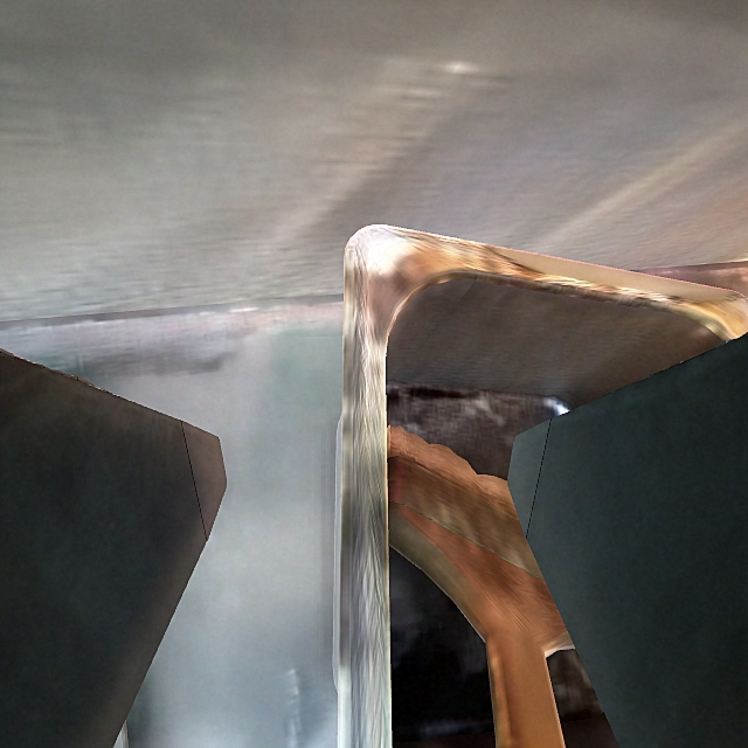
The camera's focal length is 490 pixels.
How much approach distance remains between the fingertips and the point at 355,492? Give it in cm. Digits only. 1.3
How much approach distance remains between the fingertips and the point at 134,139? Give it in cm. Digits only. 5.4
How much approach distance remains between the fingertips and the point at 388,352? Give it in cm. Digits only. 8.8
lateral/vertical alignment correction for the point at 134,139
Give it in cm. Digits only. Positive means right and down. -5.6, -4.7
Could you tell me how far to the left or right the point at 355,492 is from the fingers? Give it in cm. Digits only. Count right as positive. -0.3
In image space from the wrist cam, does the gripper go up or down toward the point at 355,492? down
